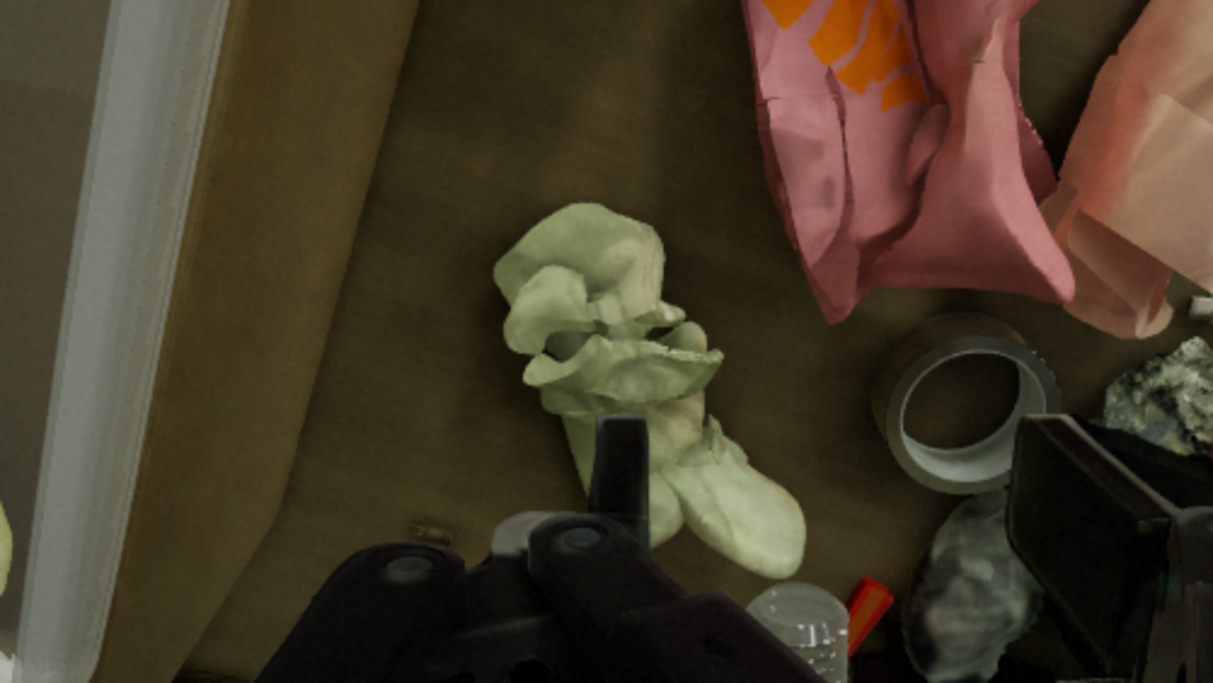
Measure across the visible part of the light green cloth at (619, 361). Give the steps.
True span ≈ 19.8 cm
Opposite edges: (544, 220), (723, 556)
Span in the image = √((723 - 544)² + (556 - 220)²) = 381 px
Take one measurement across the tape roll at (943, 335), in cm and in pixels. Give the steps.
True span ≈ 9.8 cm
Opposite edges: (906, 474), (1012, 328)
Span in the image = √((1012 - 906)² + (474 - 328)²) = 180 px
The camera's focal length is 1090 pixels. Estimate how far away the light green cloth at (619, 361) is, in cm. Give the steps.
Depth = focal length × true span / span in the image = 1090 × 19.8 / 381 = 56.6 cm
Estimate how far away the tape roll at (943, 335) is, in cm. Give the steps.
Depth = focal length × true span / span in the image = 1090 × 9.8 / 180 = 59.3 cm
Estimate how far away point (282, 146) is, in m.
0.391
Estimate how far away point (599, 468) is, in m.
0.142
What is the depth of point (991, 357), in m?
0.621
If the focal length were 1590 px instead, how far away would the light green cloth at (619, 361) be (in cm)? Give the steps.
Depth = focal length × true span / span in the image = 1590 × 19.8 / 381 = 82.6 cm
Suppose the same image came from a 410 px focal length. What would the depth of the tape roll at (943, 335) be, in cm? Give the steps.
Depth = focal length × true span / span in the image = 410 × 9.8 / 180 = 22.3 cm
